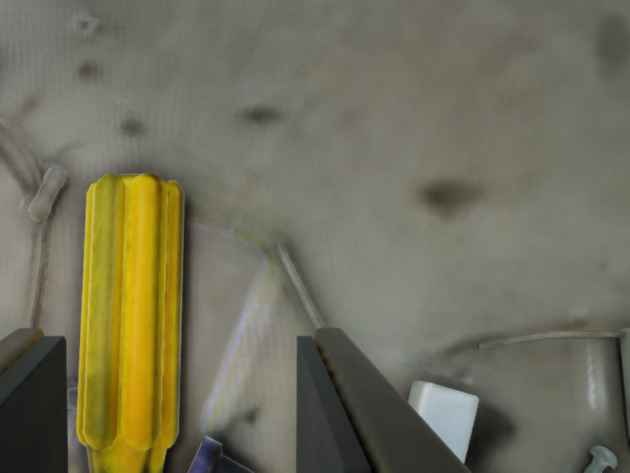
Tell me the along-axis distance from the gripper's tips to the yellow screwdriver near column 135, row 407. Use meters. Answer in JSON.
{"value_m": 0.028}

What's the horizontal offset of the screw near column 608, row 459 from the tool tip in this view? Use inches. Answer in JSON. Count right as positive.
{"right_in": 2.9}

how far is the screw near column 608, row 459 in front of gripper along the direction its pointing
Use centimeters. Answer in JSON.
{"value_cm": 3.0}

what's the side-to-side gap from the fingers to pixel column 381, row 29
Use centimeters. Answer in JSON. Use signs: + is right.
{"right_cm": 3.7}

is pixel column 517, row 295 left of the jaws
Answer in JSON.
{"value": false}

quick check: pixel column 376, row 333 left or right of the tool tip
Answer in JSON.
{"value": "right"}

